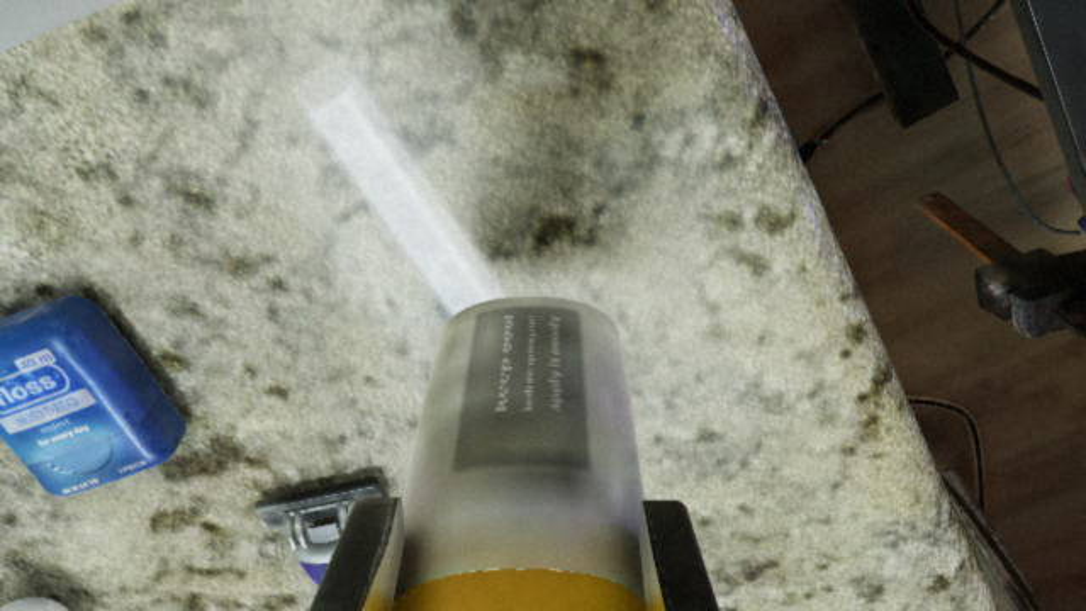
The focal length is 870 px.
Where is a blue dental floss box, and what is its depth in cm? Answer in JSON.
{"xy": [58, 401], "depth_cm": 22.9}
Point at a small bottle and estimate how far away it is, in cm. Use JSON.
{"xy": [526, 428], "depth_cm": 15.2}
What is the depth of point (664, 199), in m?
0.221
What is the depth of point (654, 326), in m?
0.239
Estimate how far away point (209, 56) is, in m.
0.204
